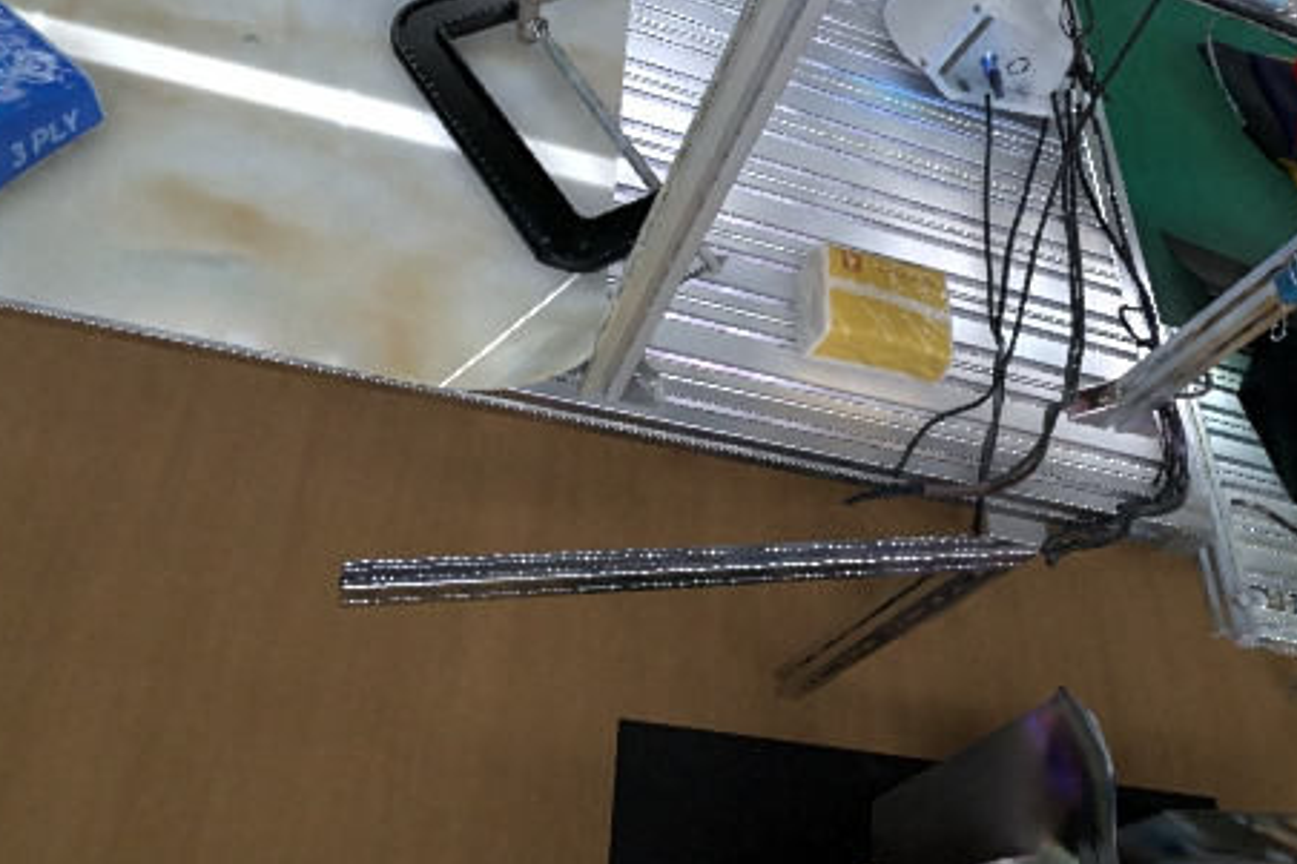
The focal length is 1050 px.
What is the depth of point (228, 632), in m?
1.306
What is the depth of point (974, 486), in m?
0.842
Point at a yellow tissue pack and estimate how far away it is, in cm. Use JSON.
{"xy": [916, 322], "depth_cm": 84.7}
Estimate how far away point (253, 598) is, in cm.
133.7
